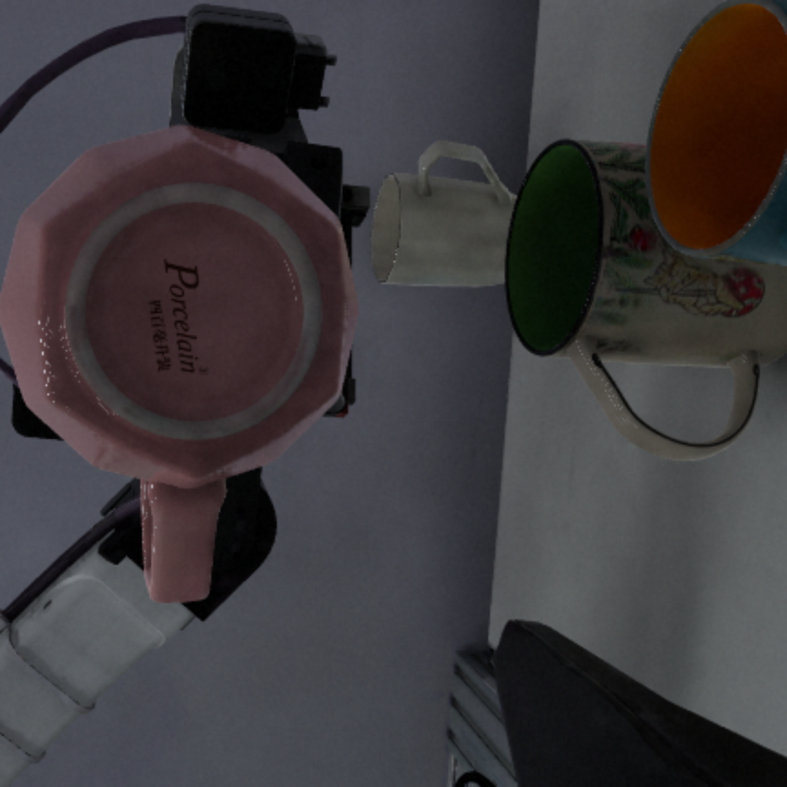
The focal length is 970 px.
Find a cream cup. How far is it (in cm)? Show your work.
Pixel: (439, 219)
Edges: (439, 285), (448, 142)
Size in pixels = √((448 − 439)² + (285 − 142)²) = 143 px
Physical size ≈ 10.7 cm
Depth = focal length × physical size / size in pixels = 970 × 10.7 / 143 = 72.6 cm
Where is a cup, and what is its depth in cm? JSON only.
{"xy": [638, 301], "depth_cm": 42.1}
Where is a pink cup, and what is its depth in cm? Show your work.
Pixel: (121, 297)
Edges: (81, 154), (277, 458)
Size in pixels = √((277 − 81)² + (458 − 154)²) = 362 px
Physical size ≈ 7.3 cm
Depth = focal length × physical size / size in pixels = 970 × 7.3 / 362 = 19.6 cm
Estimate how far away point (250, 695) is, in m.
0.84
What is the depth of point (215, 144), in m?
0.19
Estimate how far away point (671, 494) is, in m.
0.55
